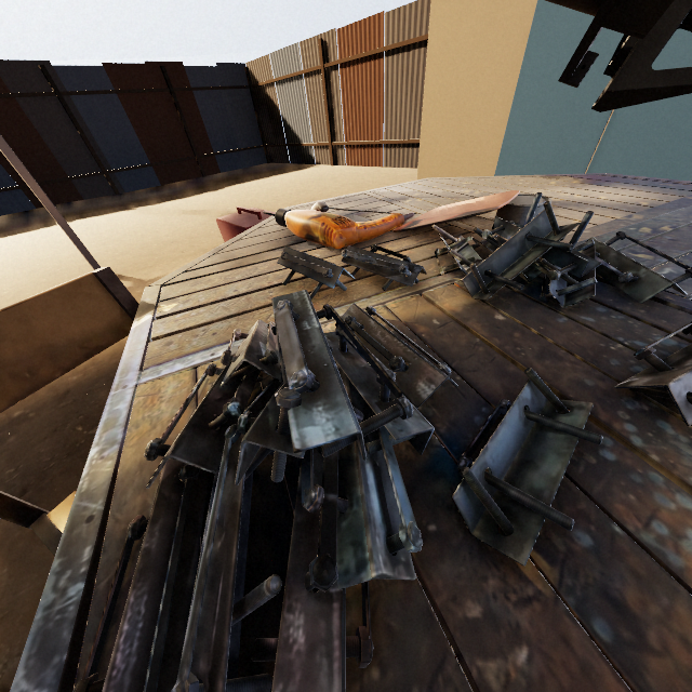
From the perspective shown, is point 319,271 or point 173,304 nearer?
point 319,271

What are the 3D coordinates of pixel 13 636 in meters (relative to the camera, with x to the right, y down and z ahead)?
(-0.777, 0.678, 0.606)

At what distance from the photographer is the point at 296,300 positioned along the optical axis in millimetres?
224

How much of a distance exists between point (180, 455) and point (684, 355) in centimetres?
44.8

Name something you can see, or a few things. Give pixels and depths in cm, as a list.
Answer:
- steel bracket [613,273]: 37.4 cm
- metal hardware [532,504]: 16.5 cm

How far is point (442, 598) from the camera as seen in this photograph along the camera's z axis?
155 mm

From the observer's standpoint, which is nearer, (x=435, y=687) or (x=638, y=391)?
(x=435, y=687)

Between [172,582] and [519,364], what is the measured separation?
1.109ft

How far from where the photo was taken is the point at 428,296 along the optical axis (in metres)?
0.40

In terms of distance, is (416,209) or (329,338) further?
(416,209)

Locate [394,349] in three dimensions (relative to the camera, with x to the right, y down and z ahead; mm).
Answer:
(47, 4, 252)

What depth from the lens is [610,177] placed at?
2.635 ft

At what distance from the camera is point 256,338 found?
0.27 meters

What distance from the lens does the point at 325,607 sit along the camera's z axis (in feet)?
0.43

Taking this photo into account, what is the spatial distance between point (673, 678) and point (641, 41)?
1.145 ft

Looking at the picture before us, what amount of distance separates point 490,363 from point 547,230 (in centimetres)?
23.7

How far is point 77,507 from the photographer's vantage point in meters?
0.21

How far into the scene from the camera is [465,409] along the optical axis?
0.813ft
